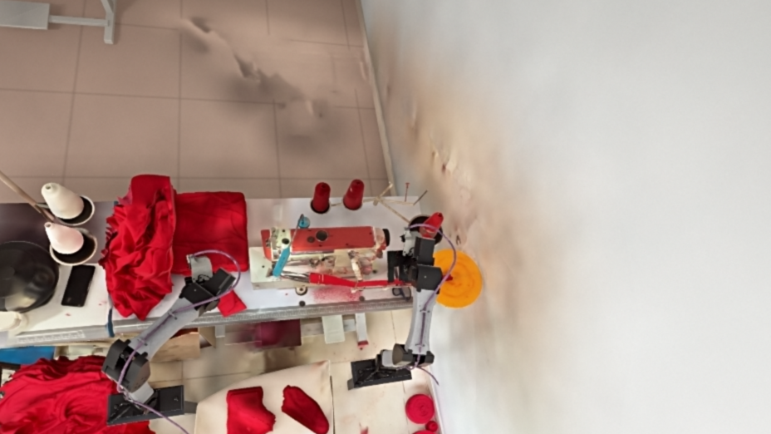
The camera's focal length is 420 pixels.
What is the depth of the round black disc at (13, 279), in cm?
144.6
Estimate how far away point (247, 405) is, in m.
1.66
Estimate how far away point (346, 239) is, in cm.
139.6
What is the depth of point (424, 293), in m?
1.13
